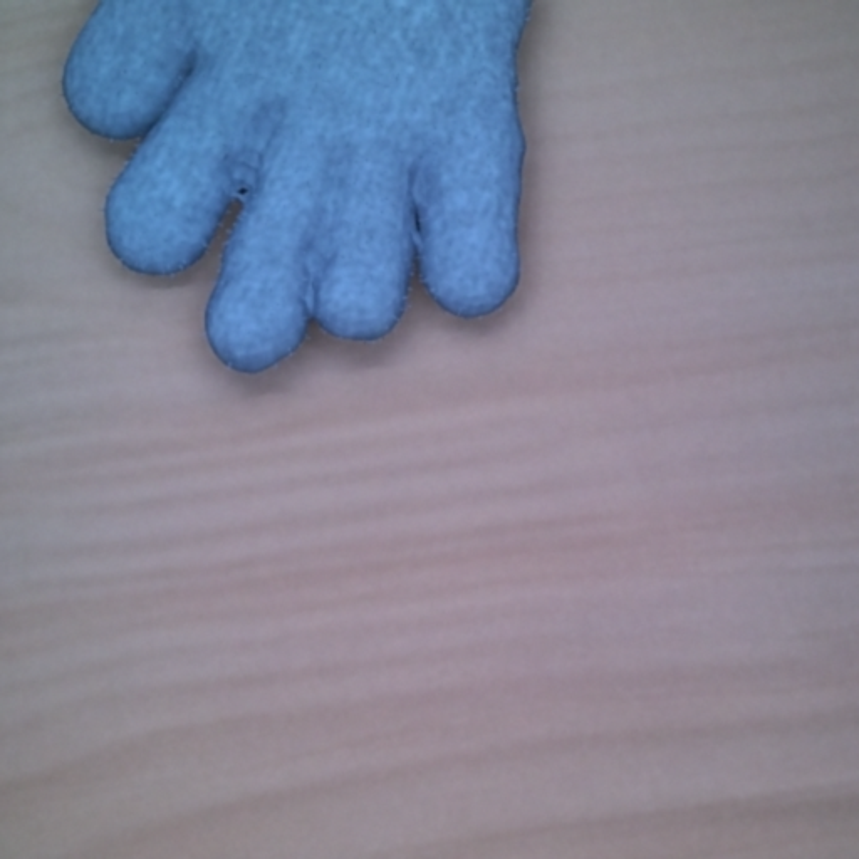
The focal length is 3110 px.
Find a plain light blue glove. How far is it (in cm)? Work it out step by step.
Position in the image: (371, 131)
Opposite edges: (110, 187), (521, 187)
Apparent span = 521 − 110 = 411 px
Actual span ≈ 7.2 cm
Distance from the camera = focal length × actual span ÷ apparent span = 3110 × 7.2 ÷ 411 = 54.5 cm
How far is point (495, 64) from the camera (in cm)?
55.0
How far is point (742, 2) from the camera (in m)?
0.566
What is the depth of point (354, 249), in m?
0.543
